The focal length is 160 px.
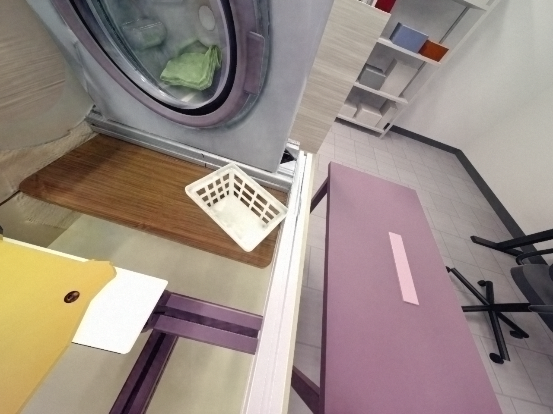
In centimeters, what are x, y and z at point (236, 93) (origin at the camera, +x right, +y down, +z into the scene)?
(-5.4, -15.5, 22.1)

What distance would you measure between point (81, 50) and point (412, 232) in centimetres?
92.3

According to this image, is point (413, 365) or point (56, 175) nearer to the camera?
point (56, 175)

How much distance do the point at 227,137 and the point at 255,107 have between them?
0.09 meters

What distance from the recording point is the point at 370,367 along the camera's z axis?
348mm

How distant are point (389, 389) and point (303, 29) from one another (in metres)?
0.63

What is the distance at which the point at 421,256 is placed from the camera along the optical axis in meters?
0.54

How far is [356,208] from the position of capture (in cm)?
59.6

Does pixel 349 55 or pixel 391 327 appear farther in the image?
pixel 349 55

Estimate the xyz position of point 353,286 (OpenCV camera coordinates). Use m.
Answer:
(0.206, 0.215, 0.434)

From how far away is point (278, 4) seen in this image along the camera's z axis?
0.17 metres

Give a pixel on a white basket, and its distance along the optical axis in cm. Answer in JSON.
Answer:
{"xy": [230, 217], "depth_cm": 31.7}

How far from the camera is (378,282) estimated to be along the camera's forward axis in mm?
457

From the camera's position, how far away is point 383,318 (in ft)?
1.34

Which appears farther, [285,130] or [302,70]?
[285,130]

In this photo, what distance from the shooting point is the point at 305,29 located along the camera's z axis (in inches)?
6.93

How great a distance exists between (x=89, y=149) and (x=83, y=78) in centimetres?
12.6

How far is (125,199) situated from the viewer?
291 millimetres
